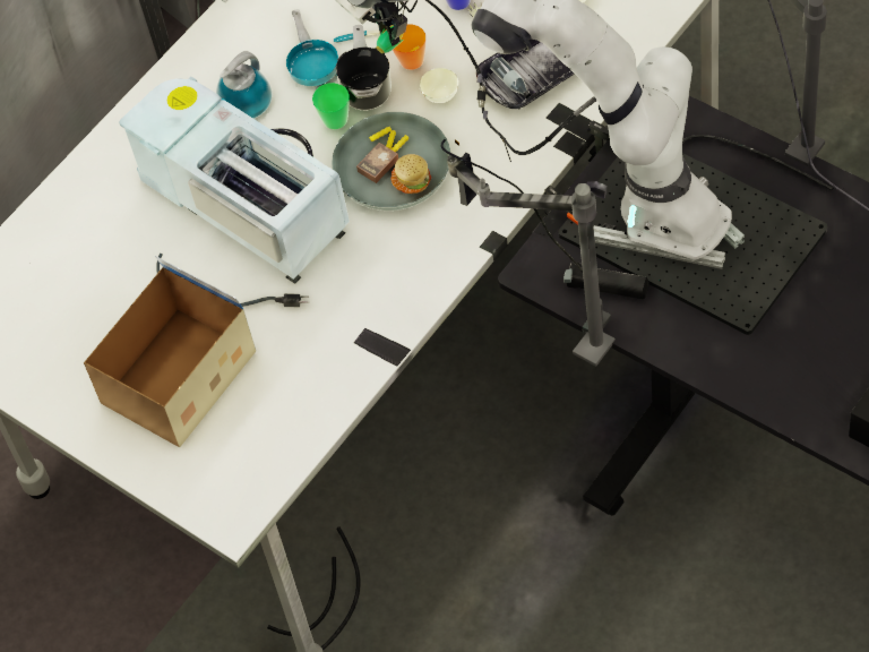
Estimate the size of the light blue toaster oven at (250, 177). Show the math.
True size ≈ 50.0 cm
Edges: (138, 102), (340, 237)
Size in pixels = √((340 − 138)² + (237 − 102)²) = 243 px
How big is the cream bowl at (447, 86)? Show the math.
True size ≈ 8.1 cm
Edges: (420, 85), (458, 85)
Size in pixels = 458 − 420 = 38 px
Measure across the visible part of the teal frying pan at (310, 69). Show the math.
True size ≈ 9.3 cm
Edges: (294, 46), (337, 51)
Size in pixels = √((337 − 294)² + (51 − 46)²) = 43 px
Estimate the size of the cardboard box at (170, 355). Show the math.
True size ≈ 31.7 cm
Edges: (128, 418), (216, 287)
Size in pixels = √((216 − 128)² + (418 − 287)²) = 158 px
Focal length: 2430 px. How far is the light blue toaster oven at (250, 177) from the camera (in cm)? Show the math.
Distance from the camera = focal length × true size ÷ size in pixels = 2430 × 50.0 ÷ 243 = 500.0 cm
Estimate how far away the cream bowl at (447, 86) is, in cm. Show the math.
Distance from the camera = focal length × true size ÷ size in pixels = 2430 × 8.1 ÷ 38 = 518.0 cm
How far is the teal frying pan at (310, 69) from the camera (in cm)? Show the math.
Distance from the camera = focal length × true size ÷ size in pixels = 2430 × 9.3 ÷ 43 = 525.6 cm
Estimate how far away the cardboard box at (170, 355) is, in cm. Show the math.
Distance from the camera = focal length × true size ÷ size in pixels = 2430 × 31.7 ÷ 158 = 487.5 cm
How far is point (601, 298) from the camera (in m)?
4.853
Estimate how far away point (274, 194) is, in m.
4.863
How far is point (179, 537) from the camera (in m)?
5.568
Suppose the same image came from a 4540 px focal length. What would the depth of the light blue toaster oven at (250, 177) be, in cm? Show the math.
Distance from the camera = focal length × true size ÷ size in pixels = 4540 × 50.0 ÷ 243 = 934.2 cm
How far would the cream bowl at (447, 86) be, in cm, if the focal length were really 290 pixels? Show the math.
Distance from the camera = focal length × true size ÷ size in pixels = 290 × 8.1 ÷ 38 = 61.8 cm
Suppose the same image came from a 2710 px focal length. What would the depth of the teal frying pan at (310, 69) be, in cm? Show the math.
Distance from the camera = focal length × true size ÷ size in pixels = 2710 × 9.3 ÷ 43 = 586.1 cm
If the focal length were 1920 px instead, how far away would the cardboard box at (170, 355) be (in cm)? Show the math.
Distance from the camera = focal length × true size ÷ size in pixels = 1920 × 31.7 ÷ 158 = 385.2 cm
